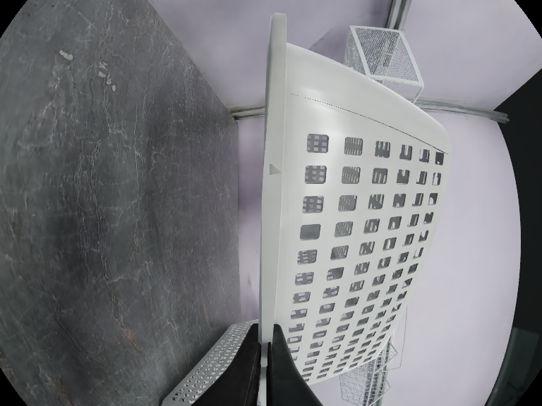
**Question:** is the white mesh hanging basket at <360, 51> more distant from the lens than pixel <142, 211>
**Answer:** yes

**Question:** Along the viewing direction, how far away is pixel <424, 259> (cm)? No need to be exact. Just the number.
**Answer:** 10

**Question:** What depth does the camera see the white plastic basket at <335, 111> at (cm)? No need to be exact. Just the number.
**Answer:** 7

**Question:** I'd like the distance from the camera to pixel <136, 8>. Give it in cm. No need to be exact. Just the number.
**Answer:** 16

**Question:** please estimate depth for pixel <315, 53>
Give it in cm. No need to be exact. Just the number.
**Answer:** 7

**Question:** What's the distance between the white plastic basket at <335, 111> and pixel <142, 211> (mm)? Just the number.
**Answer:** 228

